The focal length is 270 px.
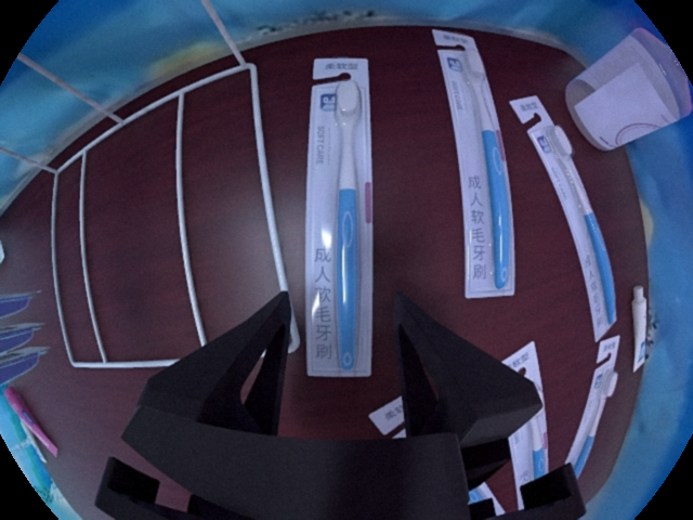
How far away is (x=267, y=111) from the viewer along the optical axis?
6.35 inches

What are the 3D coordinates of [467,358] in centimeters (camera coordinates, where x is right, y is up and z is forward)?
(3.1, -2.5, 6.1)

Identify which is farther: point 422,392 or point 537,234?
point 537,234

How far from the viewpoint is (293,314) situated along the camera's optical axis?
157 mm

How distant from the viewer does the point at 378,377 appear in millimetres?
159

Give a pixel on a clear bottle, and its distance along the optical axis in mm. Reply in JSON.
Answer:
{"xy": [607, 124], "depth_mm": 126}

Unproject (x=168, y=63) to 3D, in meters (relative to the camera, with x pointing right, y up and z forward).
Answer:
(-0.154, 0.170, 0.150)

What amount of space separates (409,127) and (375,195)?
5.6cm

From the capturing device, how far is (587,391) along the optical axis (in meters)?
0.160

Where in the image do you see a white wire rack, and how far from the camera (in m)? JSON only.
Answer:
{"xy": [196, 85], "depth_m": 0.157}

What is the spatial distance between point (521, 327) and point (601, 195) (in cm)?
15.6

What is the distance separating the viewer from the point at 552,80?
16.4cm

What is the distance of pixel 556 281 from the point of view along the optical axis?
161 millimetres

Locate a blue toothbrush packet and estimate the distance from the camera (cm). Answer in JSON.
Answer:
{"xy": [338, 131], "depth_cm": 15.7}

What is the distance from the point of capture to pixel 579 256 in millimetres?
160

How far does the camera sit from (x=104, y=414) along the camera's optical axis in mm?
156

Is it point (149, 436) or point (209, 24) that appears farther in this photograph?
point (209, 24)

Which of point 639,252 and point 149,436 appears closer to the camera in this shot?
point 149,436

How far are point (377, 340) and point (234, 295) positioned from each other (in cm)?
9.5

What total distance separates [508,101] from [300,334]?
23.8 centimetres
